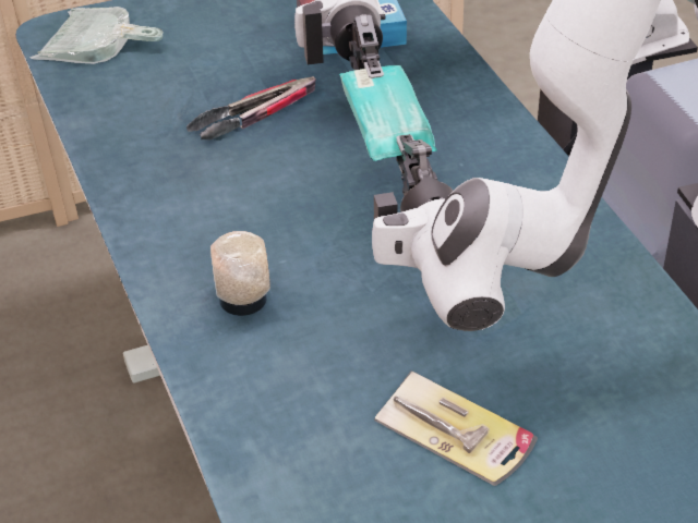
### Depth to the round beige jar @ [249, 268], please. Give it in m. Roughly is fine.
Around 1.8 m

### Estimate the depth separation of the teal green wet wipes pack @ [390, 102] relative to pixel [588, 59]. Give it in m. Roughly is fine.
Around 0.5 m

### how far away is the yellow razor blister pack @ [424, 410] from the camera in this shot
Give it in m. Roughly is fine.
Around 1.7 m

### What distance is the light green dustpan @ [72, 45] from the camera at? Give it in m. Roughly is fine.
Around 2.3 m

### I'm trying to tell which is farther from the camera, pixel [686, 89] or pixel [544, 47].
Pixel [686, 89]

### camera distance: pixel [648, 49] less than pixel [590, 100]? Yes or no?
No

